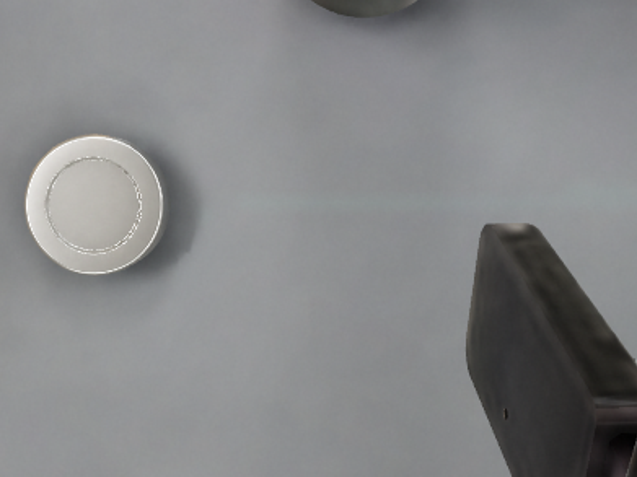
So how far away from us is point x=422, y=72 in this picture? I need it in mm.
Roughly 360 mm from the viewpoint.
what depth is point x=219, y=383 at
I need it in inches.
Maybe 14.4 in.
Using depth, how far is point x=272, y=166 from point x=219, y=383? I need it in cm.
That's roughly 9.3 cm.
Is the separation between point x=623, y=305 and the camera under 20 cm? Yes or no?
no
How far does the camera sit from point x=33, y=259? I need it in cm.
35.9 cm.
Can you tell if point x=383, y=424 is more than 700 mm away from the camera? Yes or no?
no
